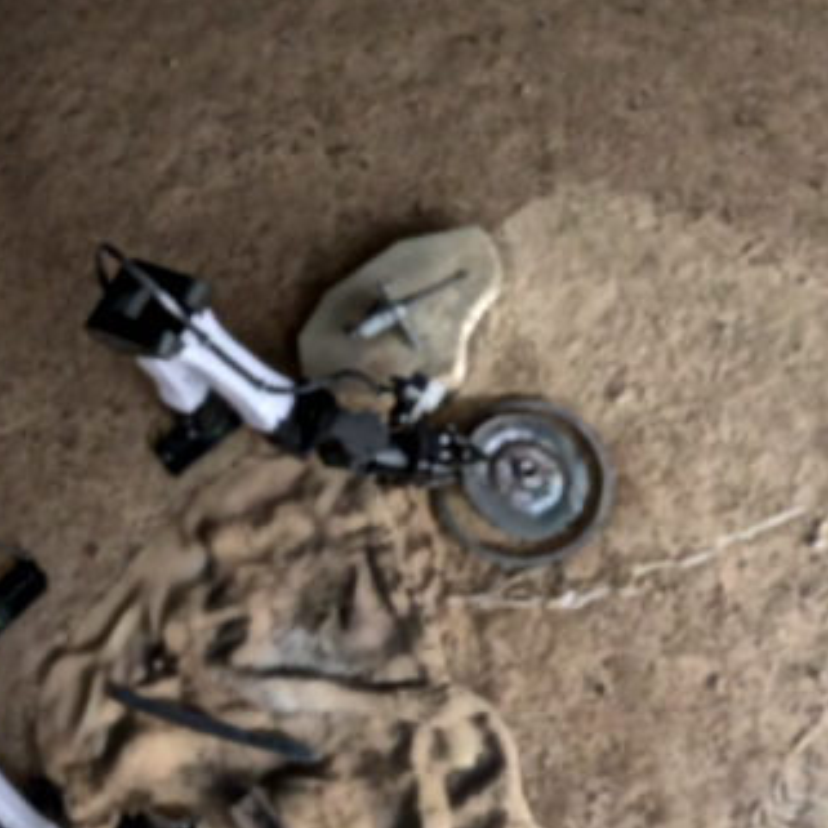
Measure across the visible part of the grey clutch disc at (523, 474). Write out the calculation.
True size ≈ 17.7 cm
Endpoints: (523, 415), (523, 539)
Apparent size = 539 - 415 = 124 px
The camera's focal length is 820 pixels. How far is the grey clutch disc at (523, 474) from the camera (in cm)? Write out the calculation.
Depth = focal length × true size / apparent size = 820 × 17.7 / 124 = 117.0 cm
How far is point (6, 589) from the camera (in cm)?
109.8
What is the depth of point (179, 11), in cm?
158.6
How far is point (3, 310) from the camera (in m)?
1.314
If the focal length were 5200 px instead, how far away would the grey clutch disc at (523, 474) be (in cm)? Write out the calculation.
Depth = focal length × true size / apparent size = 5200 × 17.7 / 124 = 742.3 cm
